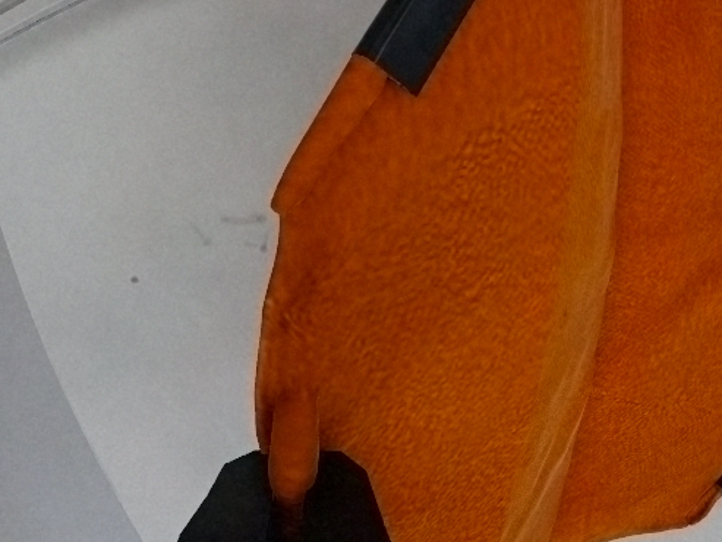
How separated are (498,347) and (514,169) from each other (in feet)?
0.147

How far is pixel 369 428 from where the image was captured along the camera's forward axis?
11.9cm

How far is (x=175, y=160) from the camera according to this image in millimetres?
189

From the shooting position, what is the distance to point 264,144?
0.185m

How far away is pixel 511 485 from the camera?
154mm

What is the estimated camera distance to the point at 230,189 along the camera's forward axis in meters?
0.191

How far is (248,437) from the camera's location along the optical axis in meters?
0.229

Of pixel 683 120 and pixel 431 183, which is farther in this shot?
pixel 683 120

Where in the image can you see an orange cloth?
[602, 328]

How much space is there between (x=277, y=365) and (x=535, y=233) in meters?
0.065

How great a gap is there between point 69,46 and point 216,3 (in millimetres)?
65

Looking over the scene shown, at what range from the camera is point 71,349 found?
22.1 cm

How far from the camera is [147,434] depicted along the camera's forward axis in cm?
23.4

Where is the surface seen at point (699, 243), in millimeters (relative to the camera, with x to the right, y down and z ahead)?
(135, -8, 183)

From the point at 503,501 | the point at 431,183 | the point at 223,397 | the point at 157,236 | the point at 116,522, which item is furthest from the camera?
the point at 116,522

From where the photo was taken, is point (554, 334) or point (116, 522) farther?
point (116, 522)

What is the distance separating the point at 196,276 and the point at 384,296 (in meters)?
0.118

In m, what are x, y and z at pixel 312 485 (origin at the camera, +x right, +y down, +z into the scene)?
(-0.009, 0.041, 0.097)
